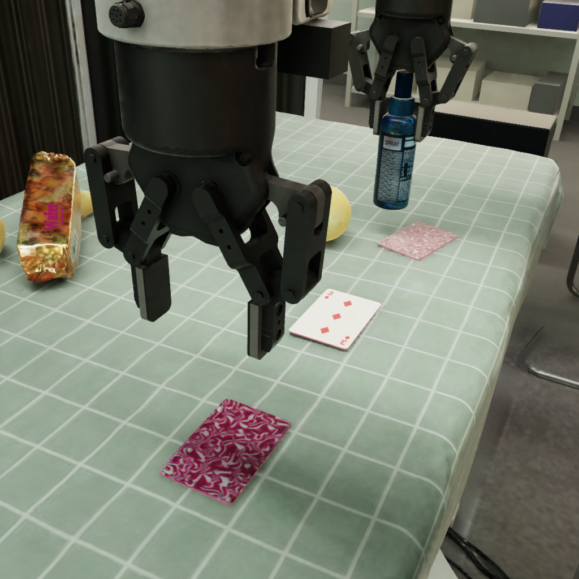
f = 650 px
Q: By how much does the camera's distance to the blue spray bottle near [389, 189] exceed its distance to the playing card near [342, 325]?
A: 5.2 inches.
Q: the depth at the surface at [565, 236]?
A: Maybe 95.1 inches.
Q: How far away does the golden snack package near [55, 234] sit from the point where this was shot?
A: About 24.9 inches from the camera.
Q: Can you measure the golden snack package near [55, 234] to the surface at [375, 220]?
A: About 14.6 inches, straight-line.
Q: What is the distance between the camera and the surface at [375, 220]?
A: Looks like 31.1 inches.
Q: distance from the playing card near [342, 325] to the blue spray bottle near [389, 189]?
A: Close to 8.1 inches.
